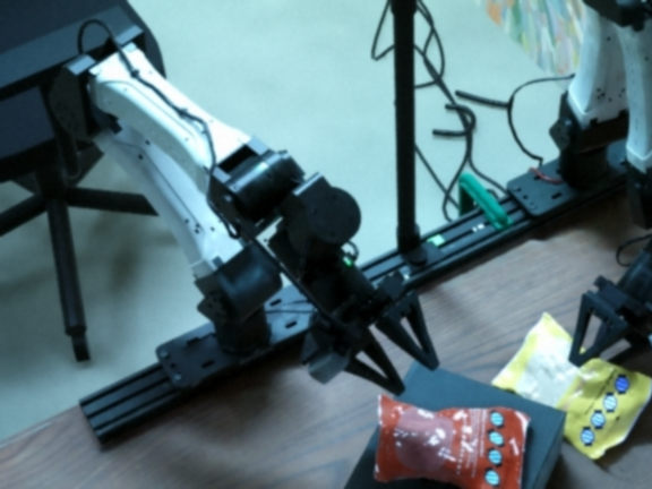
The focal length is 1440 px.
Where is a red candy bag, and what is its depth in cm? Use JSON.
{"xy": [455, 451], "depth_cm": 150.8}
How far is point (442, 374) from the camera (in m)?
1.614
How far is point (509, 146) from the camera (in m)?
2.997
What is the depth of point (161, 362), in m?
1.688
